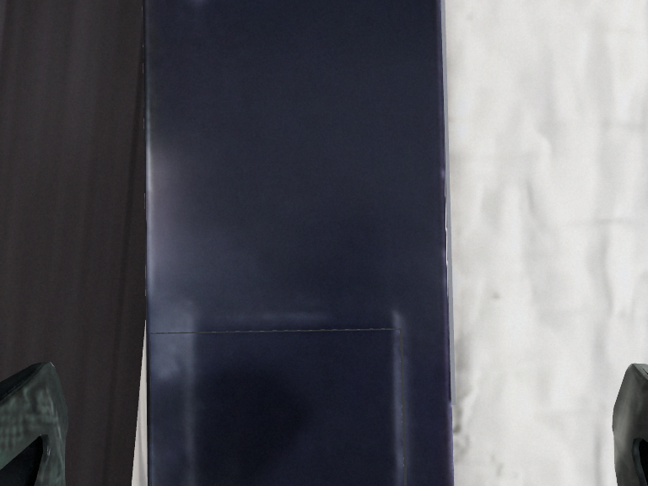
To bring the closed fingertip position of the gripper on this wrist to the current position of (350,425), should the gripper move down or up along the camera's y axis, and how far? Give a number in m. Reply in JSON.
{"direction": "down", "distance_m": 0.019}

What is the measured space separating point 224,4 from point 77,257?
545 millimetres

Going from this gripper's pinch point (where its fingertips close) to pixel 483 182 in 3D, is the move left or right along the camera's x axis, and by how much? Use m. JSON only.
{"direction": "right", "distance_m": 0.039}

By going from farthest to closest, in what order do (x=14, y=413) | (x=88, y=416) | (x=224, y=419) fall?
(x=88, y=416), (x=224, y=419), (x=14, y=413)

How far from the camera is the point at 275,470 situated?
0.150m

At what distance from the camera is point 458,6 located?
0.522 ft

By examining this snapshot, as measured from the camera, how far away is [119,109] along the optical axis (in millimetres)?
645

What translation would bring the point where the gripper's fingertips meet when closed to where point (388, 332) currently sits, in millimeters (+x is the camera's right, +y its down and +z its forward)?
(14, -4, 46)

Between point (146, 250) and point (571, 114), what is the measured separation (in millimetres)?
114

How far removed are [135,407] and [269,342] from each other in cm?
53.7

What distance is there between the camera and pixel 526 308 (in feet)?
0.514

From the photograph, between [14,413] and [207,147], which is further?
[207,147]

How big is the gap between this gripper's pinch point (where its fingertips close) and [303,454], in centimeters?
5.3

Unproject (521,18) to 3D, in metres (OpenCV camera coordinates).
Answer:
(0.052, -0.059, 0.159)

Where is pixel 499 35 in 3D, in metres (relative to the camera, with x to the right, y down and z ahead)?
(0.046, -0.054, 0.159)

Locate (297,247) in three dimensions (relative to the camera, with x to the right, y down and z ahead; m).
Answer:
(-0.007, 0.001, 0.152)

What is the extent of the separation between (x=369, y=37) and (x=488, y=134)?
3.9cm

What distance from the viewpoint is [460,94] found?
0.519ft

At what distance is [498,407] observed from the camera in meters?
0.156

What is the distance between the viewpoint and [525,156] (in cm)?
15.8

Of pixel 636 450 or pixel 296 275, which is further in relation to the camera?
pixel 296 275

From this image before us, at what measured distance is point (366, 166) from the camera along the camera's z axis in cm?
15.2

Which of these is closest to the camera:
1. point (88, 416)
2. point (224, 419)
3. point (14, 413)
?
point (14, 413)

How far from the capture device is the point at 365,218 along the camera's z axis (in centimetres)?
15.2

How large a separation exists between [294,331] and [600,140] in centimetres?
9.3

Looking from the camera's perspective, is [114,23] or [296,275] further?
[114,23]

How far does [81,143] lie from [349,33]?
55.9 cm
